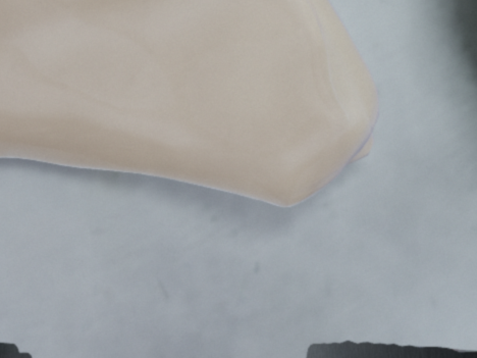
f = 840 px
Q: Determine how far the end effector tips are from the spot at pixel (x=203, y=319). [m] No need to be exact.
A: 0.20
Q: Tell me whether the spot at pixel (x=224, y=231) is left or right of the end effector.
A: right
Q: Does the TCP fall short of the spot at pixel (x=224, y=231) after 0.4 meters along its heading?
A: no
